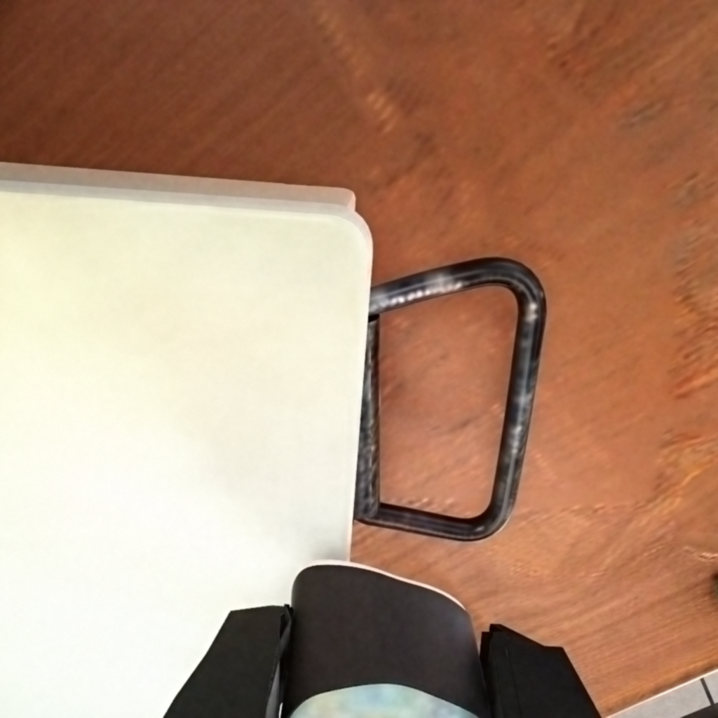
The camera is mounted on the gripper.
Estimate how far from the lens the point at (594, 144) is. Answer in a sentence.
The camera depth at the point at (594, 144) is 0.187 meters.
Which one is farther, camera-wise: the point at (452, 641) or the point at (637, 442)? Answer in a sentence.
Measured from the camera, the farther of the point at (452, 641) and the point at (637, 442) is the point at (637, 442).
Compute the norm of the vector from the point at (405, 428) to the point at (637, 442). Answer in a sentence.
Going straight from the point at (405, 428) to the point at (637, 442) covers 0.092 meters.
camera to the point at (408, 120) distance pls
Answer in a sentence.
The camera depth at the point at (408, 120) is 0.185 meters.
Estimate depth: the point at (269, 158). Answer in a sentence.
Seen from the camera, the point at (269, 158) lies at a depth of 0.191 meters.
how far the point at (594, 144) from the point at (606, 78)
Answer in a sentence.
In the real scene, the point at (594, 144) and the point at (606, 78) are separated by 0.019 meters, point to point.
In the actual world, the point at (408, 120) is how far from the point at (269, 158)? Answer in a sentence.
The point at (269, 158) lies at a distance from the point at (408, 120) of about 0.047 meters.
